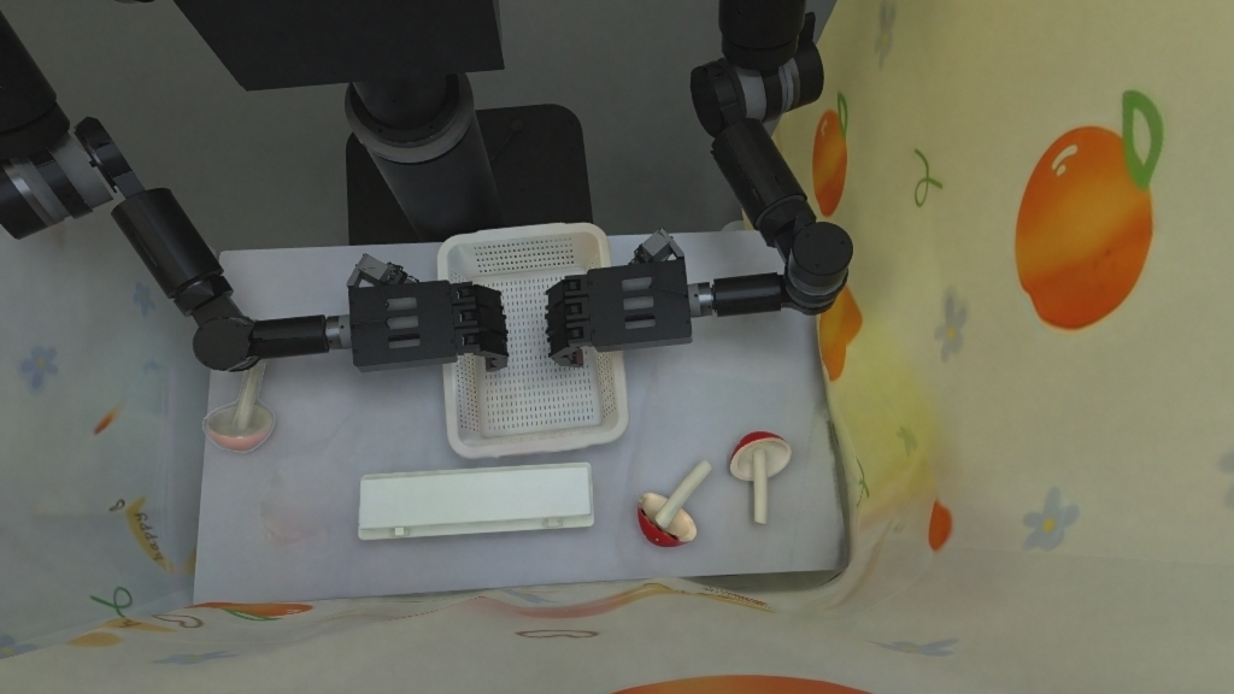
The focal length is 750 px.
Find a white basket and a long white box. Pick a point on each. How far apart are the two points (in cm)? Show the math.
White basket: pixel (533, 437), depth ≈ 112.8 cm
Long white box: pixel (474, 494), depth ≈ 109.3 cm
Gap across the image ≈ 11.4 cm
Depth gap = 112.8 - 109.3 = 3.5 cm
Straight-line distance = √(gap across the image² + depth gap²) = √(11.4² + 3.5²) = 11.9 cm
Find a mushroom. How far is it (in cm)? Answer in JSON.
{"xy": [254, 417], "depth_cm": 115.4}
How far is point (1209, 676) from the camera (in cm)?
34.8
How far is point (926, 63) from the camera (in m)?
0.843
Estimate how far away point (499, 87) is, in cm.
217.9
